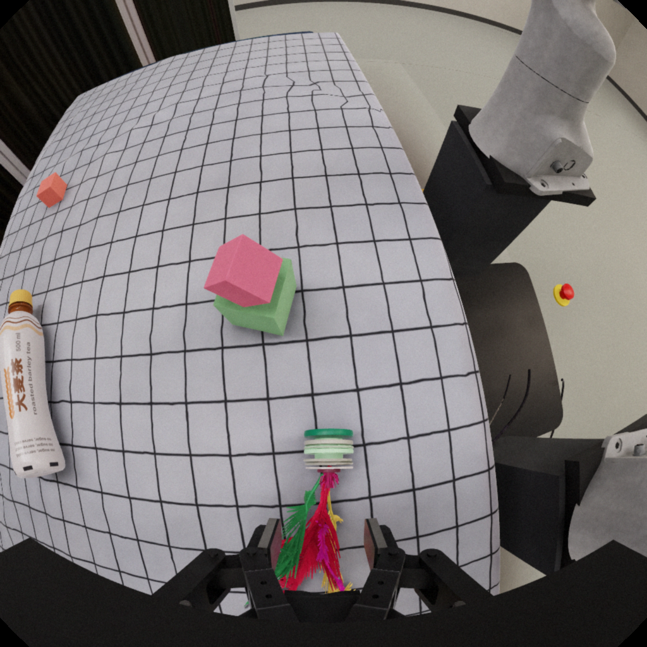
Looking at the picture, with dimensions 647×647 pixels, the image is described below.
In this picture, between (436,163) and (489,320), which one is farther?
(489,320)

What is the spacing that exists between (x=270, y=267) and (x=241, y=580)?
0.609 ft

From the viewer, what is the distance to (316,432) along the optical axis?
0.679ft

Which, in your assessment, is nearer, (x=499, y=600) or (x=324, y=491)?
(x=499, y=600)

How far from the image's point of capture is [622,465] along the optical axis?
0.170m

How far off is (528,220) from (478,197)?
0.138 meters

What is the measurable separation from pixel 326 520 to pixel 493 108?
47.9 centimetres

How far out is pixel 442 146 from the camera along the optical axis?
0.416 meters

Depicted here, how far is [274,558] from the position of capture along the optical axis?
0.421 ft

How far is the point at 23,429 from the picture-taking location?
6.97 inches

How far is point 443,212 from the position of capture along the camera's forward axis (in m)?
0.468

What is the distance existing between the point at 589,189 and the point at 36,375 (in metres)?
0.782

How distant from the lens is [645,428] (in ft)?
0.673

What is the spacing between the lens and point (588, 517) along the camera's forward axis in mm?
171

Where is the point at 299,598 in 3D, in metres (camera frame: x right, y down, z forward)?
(-0.009, 0.108, 0.083)

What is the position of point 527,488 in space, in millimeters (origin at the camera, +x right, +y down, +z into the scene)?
(253, 204, 275)

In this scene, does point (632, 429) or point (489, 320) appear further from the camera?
point (489, 320)
